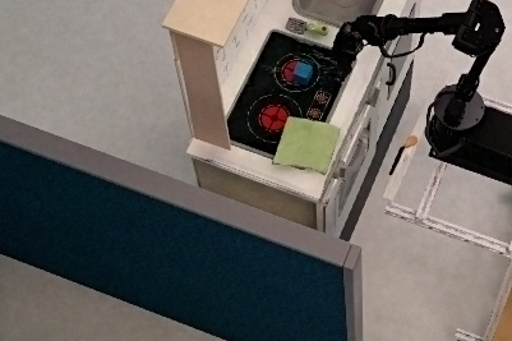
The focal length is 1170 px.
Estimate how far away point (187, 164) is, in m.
3.01
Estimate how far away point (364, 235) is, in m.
2.93
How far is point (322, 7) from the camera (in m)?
2.55
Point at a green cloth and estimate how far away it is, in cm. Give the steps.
Location: (296, 147)
Endpoints: (280, 138), (333, 153)
Size in pixels = √((333 − 280)² + (153 − 138)²) = 55 px
True size ≈ 10.7 cm
Depth = focal length × true size ÷ size in pixels = 1170 × 10.7 ÷ 55 = 227.6 cm
